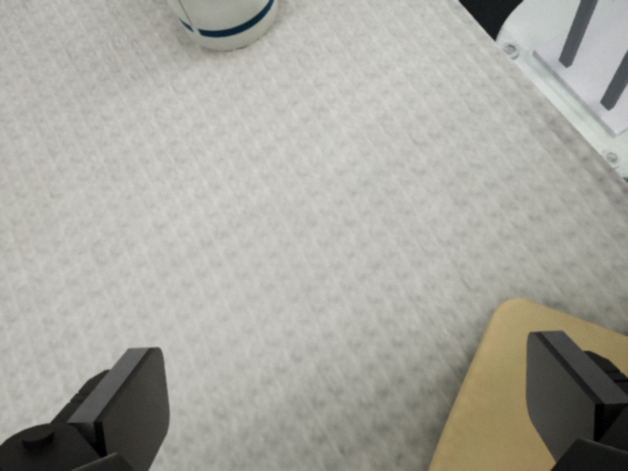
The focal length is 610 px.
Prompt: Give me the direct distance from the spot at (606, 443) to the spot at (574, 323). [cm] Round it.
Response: 13cm

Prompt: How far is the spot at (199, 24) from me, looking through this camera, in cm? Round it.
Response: 30cm

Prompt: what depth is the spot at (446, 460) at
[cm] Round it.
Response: 20cm

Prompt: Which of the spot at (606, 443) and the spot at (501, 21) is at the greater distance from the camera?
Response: the spot at (501, 21)

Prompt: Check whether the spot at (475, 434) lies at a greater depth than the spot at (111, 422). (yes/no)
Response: yes

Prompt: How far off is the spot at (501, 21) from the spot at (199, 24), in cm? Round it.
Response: 54cm

